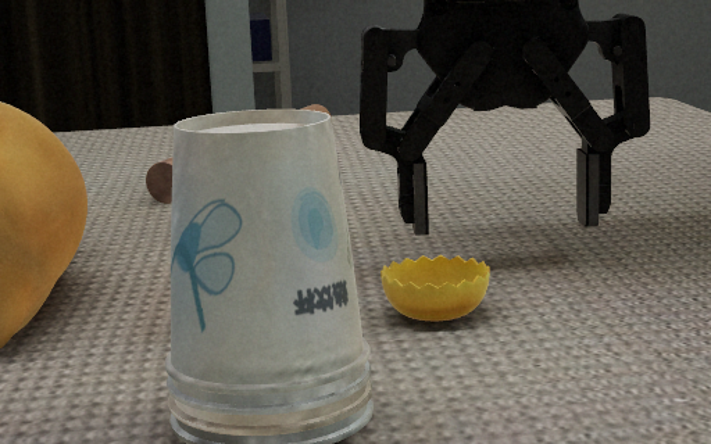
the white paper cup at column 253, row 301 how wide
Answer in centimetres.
~6.1 cm
